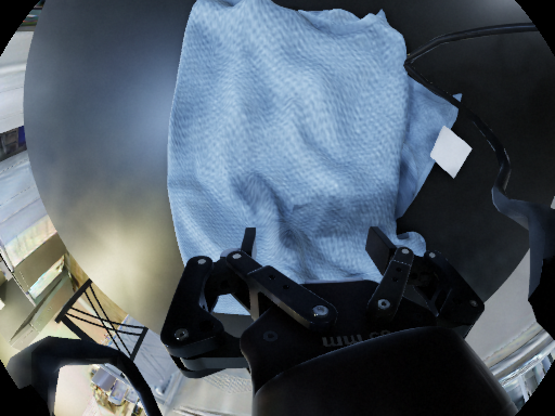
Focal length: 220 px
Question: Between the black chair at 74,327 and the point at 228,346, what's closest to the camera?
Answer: the point at 228,346

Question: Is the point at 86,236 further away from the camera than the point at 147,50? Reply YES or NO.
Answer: YES

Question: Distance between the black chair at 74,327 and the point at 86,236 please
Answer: roughly 83.0 cm

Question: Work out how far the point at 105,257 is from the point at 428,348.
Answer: roughly 49.8 cm

